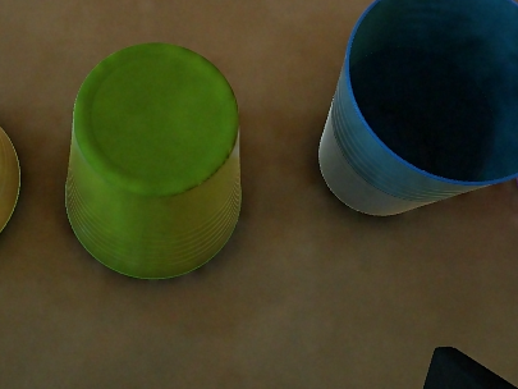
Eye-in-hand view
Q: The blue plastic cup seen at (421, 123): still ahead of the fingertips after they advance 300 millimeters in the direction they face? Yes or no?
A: No.
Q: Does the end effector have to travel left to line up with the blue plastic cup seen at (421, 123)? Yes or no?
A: No.
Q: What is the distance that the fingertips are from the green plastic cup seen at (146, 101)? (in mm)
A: 114 millimeters.
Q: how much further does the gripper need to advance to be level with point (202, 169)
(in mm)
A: 97 millimeters.
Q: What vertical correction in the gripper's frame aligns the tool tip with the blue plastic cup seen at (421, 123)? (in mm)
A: 21 millimeters down.
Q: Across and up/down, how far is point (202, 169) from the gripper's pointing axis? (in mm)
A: 9 millimeters to the right / 13 millimeters down.
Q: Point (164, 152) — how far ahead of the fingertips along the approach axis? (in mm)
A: 102 millimeters.
